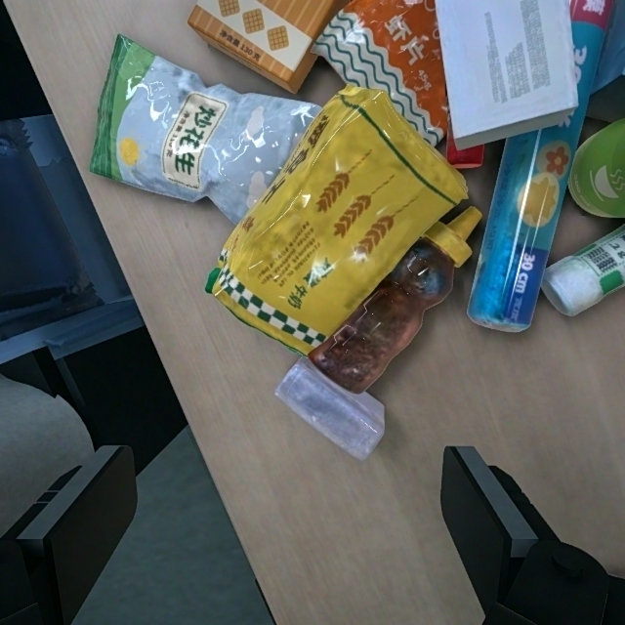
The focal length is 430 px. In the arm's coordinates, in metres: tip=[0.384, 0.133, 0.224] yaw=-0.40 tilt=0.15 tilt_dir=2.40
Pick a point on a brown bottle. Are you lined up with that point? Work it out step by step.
Brown bottle: at (395, 295)
Where the gripper would land: (338, 331)
Gap right in the image ≈ 0.039 m
Gap up in the image ≈ 0.025 m
Image right, in the arm's axes = (cos(yaw), sin(yaw)) = (cos(-0.40), sin(-0.40)) = (0.921, -0.389)
Image up, in the arm's axes = (-sin(yaw), cos(yaw)) = (0.389, 0.921)
Move = gap right × image right + gap up × image up = 0.039 × (0.921, -0.389) + 0.025 × (0.389, 0.921) = (0.046, 0.008) m
New position = tip + move = (0.384, 0.133) + (0.046, 0.008) = (0.430, 0.141) m
Distance to move = √(0.046² + 0.008²) = 0.047 m
Lined up (within 0.02 m)? 0.047 ≥ 0.02, so no
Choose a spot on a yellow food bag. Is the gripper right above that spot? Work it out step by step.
Yellow food bag: at (395, 190)
Where the gripper would land: (338, 331)
Gap right in the image ≈ 0.036 m
Gap up in the image ≈ 0.093 m
Image right, in the arm's axes = (cos(yaw), sin(yaw)) = (cos(-0.40), sin(-0.40)) = (0.921, -0.389)
Image up, in the arm's axes = (-sin(yaw), cos(yaw)) = (0.389, 0.921)
Move = gap right × image right + gap up × image up = 0.036 × (0.921, -0.389) + 0.093 × (0.389, 0.921) = (0.069, 0.072) m
New position = tip + move = (0.384, 0.133) + (0.069, 0.072) = (0.453, 0.205) m
Distance to move = √(0.069² + 0.072²) = 0.100 m
Lined up (within 0.02 m)? 0.100 ≥ 0.02, so no
